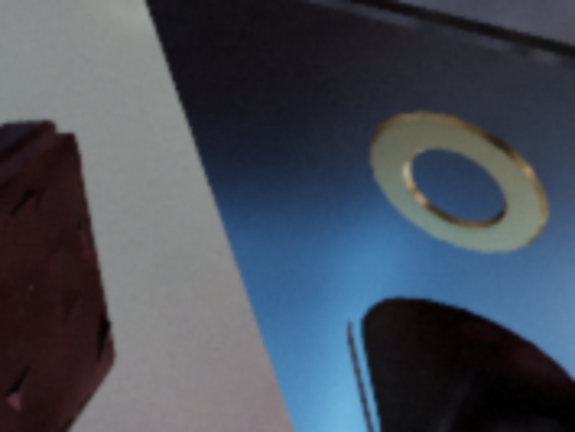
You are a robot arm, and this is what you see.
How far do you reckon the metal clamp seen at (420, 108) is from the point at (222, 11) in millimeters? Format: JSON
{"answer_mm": 12}
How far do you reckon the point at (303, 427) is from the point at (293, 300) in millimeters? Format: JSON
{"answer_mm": 24}
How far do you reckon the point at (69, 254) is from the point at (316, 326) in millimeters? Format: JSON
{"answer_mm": 20}
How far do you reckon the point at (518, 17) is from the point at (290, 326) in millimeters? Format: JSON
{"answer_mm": 41}
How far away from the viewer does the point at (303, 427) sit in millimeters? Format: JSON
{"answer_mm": 92}
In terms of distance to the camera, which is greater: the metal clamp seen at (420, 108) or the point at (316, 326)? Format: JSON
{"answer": "point at (316, 326)"}
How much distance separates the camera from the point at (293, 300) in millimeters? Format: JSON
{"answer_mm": 73}
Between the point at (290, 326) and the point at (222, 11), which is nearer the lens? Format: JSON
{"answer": "point at (222, 11)"}
